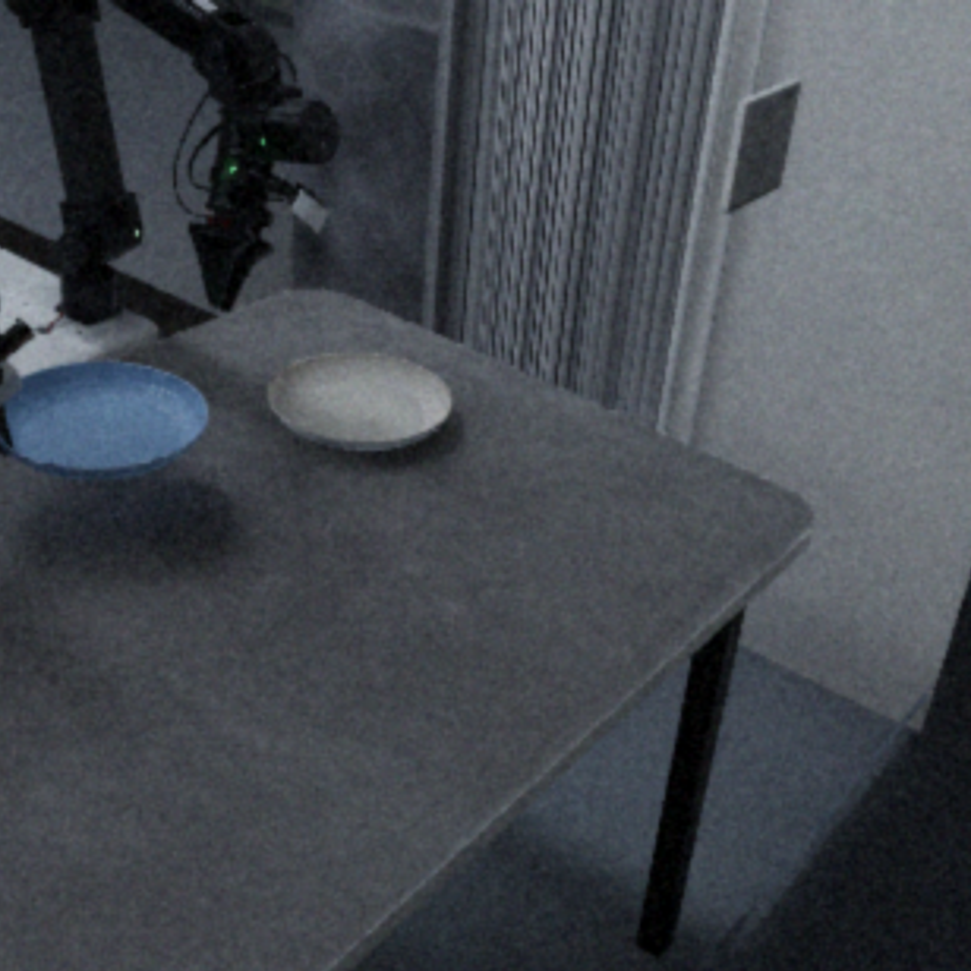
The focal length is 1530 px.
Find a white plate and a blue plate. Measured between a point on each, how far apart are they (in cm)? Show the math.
White plate: pixel (338, 398), depth ≈ 170.5 cm
Blue plate: pixel (140, 427), depth ≈ 147.6 cm
Gap in the image plane ≈ 15.5 cm
Depth gap = 170.5 − 147.6 = 22.9 cm
Straight-line distance = √(gap in the image plane² + depth gap²) = √(15.5² + 22.9²) = 27.7 cm
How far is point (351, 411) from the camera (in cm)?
168.6
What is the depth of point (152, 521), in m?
1.472
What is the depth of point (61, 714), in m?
1.237
